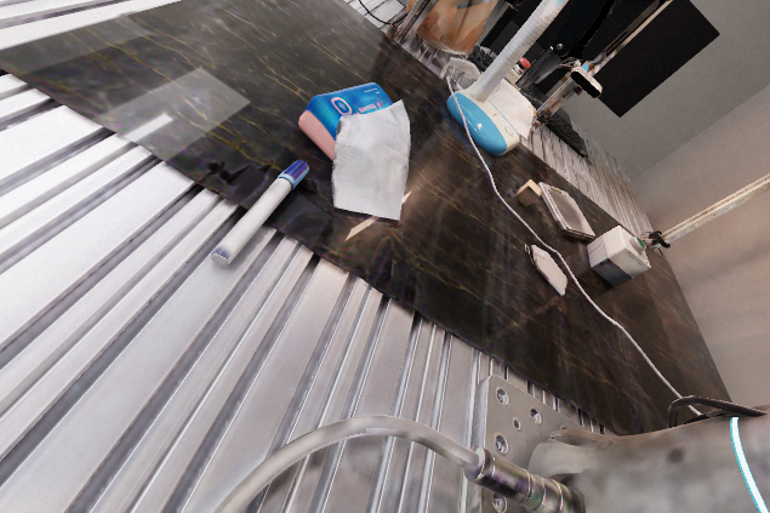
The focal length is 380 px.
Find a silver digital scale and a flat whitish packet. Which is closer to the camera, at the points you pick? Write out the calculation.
Silver digital scale: at (570, 224), depth ≈ 73.7 cm
Flat whitish packet: at (542, 260), depth ≈ 61.3 cm
Depths: 61.3 < 73.7
Answer: flat whitish packet
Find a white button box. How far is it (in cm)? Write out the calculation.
Location: (623, 261)
Edge pixels: (594, 270), (642, 242)
Size in pixels = √((642 - 594)² + (270 - 242)²) = 56 px
True size ≈ 9.8 cm
Distance = focal length · true size / size in pixels = 380 · 9.8 / 56 = 66.5 cm
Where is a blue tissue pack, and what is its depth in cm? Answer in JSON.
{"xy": [359, 137], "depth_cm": 43.2}
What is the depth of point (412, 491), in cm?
29.2
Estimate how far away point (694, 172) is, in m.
1.287
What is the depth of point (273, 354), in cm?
29.1
